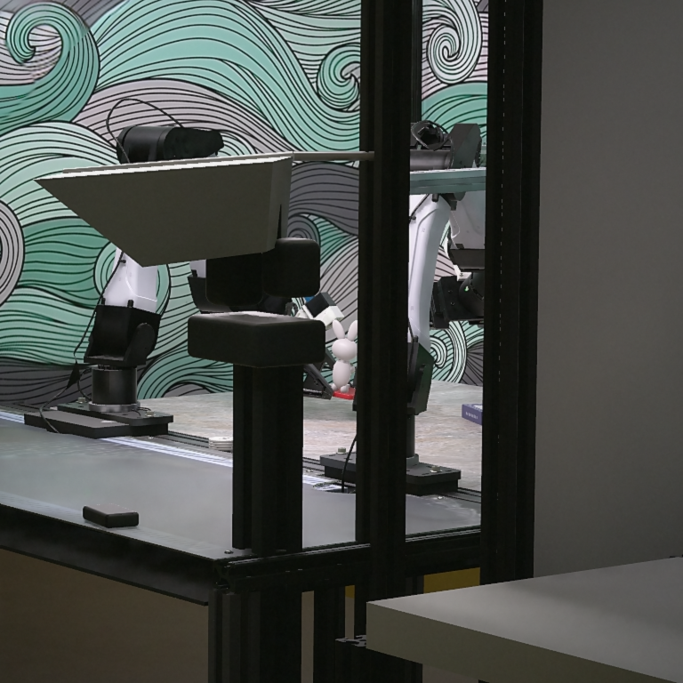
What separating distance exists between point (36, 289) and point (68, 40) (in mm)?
373

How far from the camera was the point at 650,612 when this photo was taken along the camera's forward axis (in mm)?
2639

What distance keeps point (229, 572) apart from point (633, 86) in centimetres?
65.6

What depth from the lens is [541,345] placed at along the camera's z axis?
9.360 ft

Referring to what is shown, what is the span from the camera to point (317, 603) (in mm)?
4761

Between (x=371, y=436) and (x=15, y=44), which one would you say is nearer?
(x=371, y=436)

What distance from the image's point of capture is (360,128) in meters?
2.940

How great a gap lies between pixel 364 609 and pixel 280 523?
14.7 centimetres

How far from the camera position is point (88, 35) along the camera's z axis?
415.2 cm

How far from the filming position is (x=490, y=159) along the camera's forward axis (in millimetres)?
2777

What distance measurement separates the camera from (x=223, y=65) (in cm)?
431.0

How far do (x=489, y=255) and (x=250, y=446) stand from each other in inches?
13.47

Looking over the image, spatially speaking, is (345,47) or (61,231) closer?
(61,231)

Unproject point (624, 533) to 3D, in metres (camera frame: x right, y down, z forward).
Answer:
(0.300, 0.203, 2.950)

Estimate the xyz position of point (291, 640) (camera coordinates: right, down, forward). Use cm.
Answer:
(-5.3, 31.5, 293.1)

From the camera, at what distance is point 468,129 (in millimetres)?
3482

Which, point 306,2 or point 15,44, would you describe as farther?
point 306,2
